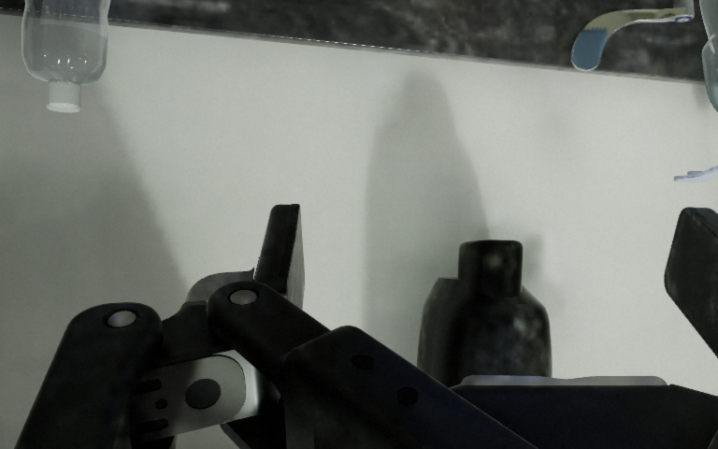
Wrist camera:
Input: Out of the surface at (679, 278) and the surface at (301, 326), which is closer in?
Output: In the depth comparison of the surface at (679, 278) and the surface at (301, 326), the closer one is the surface at (301, 326).
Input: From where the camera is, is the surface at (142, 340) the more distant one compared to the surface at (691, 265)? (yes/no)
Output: no
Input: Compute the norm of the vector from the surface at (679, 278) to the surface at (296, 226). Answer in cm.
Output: The surface at (296, 226) lies at a distance from the surface at (679, 278) of about 8.7 centimeters.
